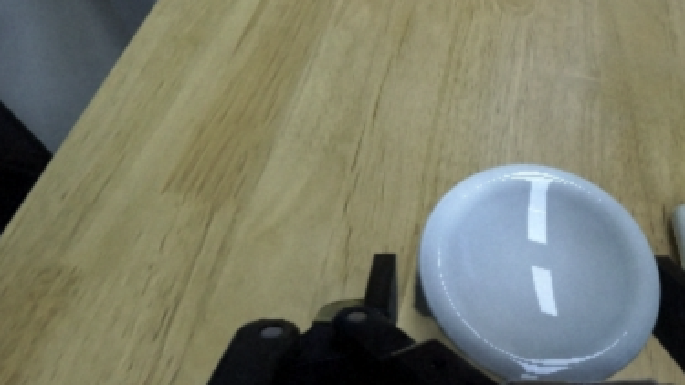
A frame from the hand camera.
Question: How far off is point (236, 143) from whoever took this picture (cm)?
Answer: 32.5 cm

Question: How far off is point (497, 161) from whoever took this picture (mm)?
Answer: 304 mm

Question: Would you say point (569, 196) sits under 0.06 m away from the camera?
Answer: no

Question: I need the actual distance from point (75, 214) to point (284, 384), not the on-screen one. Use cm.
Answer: 23.9 cm

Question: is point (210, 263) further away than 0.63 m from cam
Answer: no

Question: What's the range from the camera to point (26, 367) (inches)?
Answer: 10.3 in

